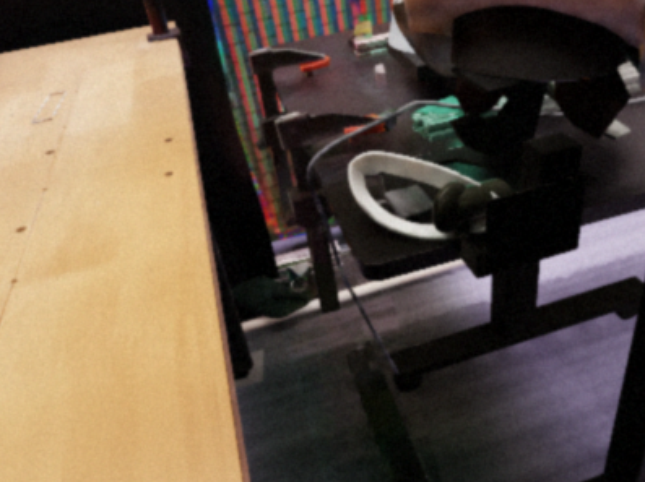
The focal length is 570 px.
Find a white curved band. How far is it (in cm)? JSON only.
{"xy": [467, 215], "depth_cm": 41.1}
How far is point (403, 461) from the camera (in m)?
1.082
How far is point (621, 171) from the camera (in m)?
0.483
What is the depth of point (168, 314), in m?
0.369
